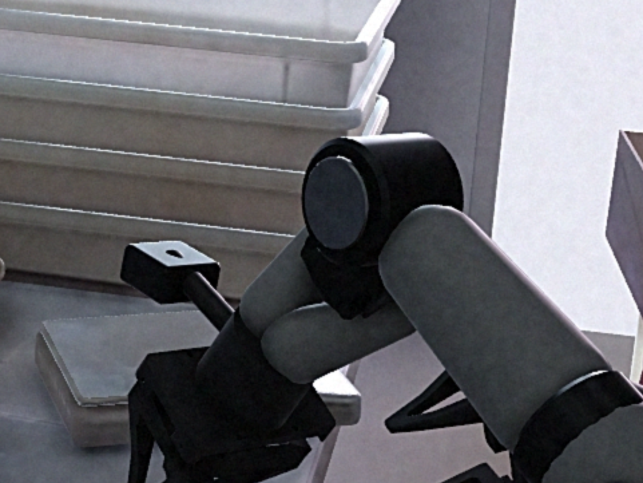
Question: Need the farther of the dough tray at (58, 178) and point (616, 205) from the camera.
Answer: point (616, 205)

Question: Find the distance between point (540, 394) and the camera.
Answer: 0.78 meters

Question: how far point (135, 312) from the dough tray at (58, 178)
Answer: 0.13 meters

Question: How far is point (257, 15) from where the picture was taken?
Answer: 1.71 meters

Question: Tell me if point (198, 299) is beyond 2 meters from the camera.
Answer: no

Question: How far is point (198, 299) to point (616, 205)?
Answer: 1.71 meters

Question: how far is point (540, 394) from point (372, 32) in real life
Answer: 0.74 meters

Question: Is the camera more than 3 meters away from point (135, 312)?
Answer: no

